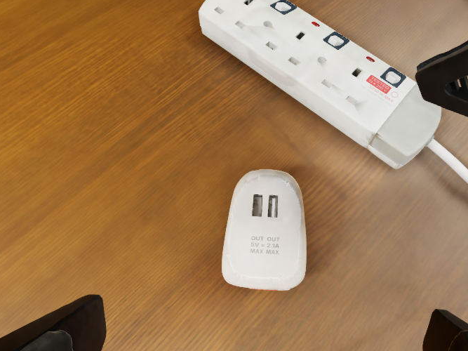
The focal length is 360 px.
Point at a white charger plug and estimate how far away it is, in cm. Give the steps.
Location: (275, 207)
Opposite edges: (262, 289), (270, 169)
Apparent span = √((270 - 262)² + (289 - 169)²) = 120 px
Actual span ≈ 6.9 cm
Depth = focal length × actual span / apparent span = 360 × 6.9 / 120 = 20.7 cm
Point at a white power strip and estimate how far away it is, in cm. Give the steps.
Location: (255, 31)
Opposite edges: (297, 100), (343, 35)
Apparent span = √((343 - 297)² + (100 - 35)²) = 80 px
Actual span ≈ 6.6 cm
Depth = focal length × actual span / apparent span = 360 × 6.6 / 80 = 29.7 cm
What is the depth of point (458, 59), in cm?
14.0
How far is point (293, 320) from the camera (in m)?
0.230
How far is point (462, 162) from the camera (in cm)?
27.8
